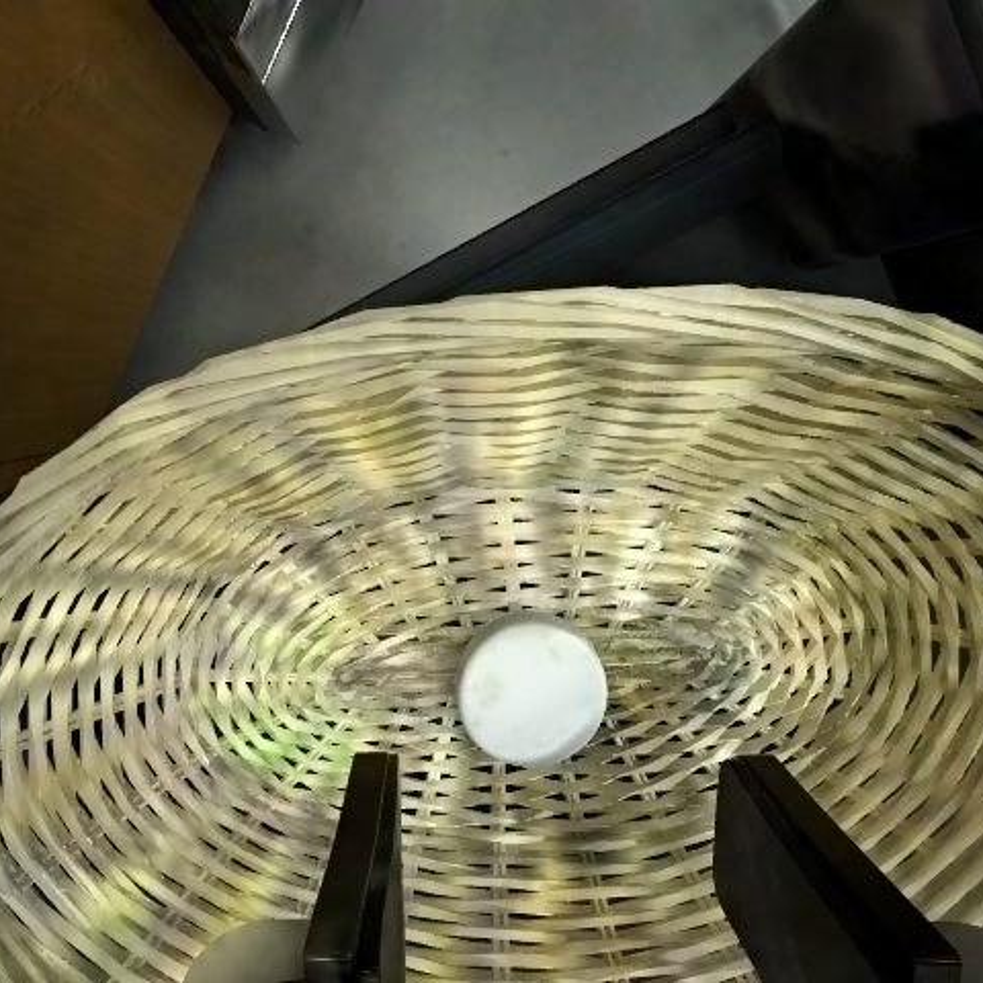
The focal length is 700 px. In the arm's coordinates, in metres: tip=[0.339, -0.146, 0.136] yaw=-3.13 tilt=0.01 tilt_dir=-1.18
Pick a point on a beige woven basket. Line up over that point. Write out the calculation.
Beige woven basket: at (732, 353)
Spot straight below the gripper: (517, 659)
Error right in the image ≈ 0.028 m
Error up in the image ≈ 0.067 m
Image right, in the arm's axes = (cos(yaw), sin(yaw)) = (cos(-3.13), sin(-3.13)) = (-1.000, -0.012)
Image up, in the arm's axes = (-sin(yaw), cos(yaw)) = (0.012, -1.000)
Move = error right × image right + error up × image up = 0.028 × (-1.000, -0.012) + 0.067 × (0.012, -1.000) = (-0.027, -0.067) m
New position = tip + move = (0.339, -0.146) + (-0.027, -0.067) = (0.312, -0.213) m
Length of the move = √((-0.027)² + (-0.067)²) = 0.072 m
Already lined up (within 0.02 m)? 0.072 ≥ 0.02, so no
